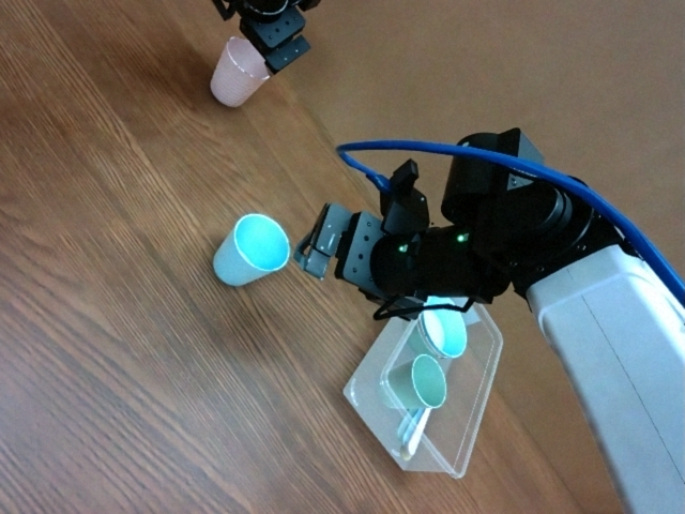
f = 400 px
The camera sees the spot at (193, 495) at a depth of 40.3 centimeters.
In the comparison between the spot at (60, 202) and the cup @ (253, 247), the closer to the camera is the spot at (60, 202).
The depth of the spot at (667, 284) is 17.5 centimeters.
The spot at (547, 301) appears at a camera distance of 20.2 centimeters.
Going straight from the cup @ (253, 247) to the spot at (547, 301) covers 41.0 centimeters.
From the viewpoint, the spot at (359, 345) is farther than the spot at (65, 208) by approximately 20.5 centimeters.
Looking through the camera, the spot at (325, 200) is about 72.4 centimeters away.
